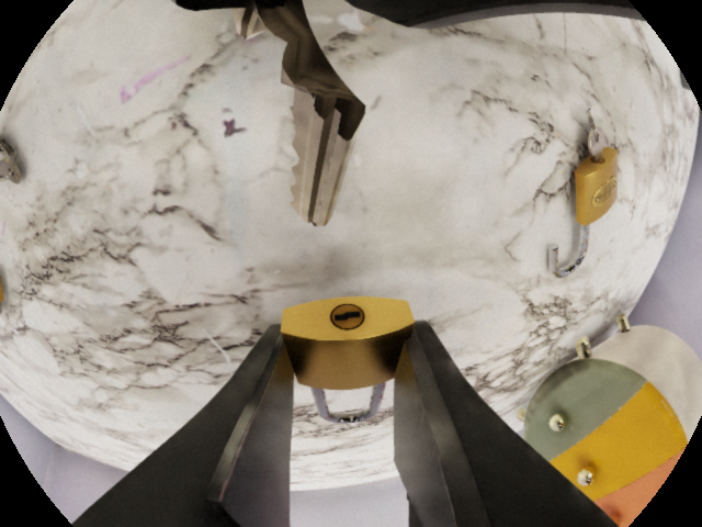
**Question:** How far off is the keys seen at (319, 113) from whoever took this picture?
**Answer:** The scene depth at the keys seen at (319, 113) is 16 millimeters.

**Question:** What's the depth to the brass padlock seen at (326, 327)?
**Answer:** From the lens, the brass padlock seen at (326, 327) is about 56 millimeters away.

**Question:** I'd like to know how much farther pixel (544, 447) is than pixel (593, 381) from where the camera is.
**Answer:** The difference in camera distance, pixel (544, 447) minus pixel (593, 381), is 44 millimeters.

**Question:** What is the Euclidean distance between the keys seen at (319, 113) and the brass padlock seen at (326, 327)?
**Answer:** In the real scene, the keys seen at (319, 113) and the brass padlock seen at (326, 327) are separated by 47 millimeters, point to point.

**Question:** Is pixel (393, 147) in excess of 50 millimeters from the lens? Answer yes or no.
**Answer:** yes

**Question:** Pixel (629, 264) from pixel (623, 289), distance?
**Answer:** In the real scene, pixel (629, 264) and pixel (623, 289) are separated by 51 millimeters, point to point.

